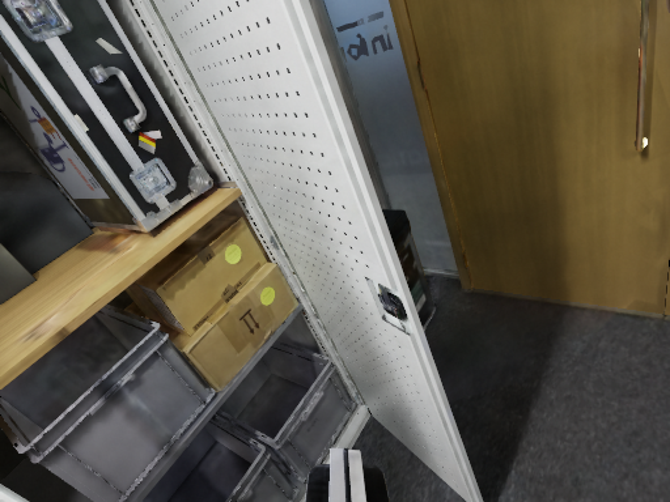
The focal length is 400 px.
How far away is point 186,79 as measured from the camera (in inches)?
43.16

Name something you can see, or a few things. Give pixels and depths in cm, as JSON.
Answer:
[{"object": "open cupboard door", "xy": [357, 307], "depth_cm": 108.7}, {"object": "board", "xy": [165, 225], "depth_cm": 119.0}, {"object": "cardboard box", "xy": [232, 352], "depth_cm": 130.4}]

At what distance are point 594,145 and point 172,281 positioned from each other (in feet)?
5.010

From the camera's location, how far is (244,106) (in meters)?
0.886

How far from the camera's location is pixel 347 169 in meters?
0.703

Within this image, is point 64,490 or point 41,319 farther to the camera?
point 64,490

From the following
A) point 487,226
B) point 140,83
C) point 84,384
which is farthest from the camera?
point 487,226

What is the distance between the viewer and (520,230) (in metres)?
1.870

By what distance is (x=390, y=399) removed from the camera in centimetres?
138.6

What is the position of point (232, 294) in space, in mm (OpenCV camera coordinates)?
(-339, 145, 1331)

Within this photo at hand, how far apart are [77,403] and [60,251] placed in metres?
0.614

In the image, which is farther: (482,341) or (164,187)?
(482,341)

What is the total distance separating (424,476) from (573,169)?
4.354ft

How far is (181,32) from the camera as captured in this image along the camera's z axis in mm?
914

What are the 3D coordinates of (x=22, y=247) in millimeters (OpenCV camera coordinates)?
(-985, -10, 1272)

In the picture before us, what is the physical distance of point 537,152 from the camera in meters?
1.600

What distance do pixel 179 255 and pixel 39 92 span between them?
1.781 feet

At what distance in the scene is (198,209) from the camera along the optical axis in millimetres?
1225
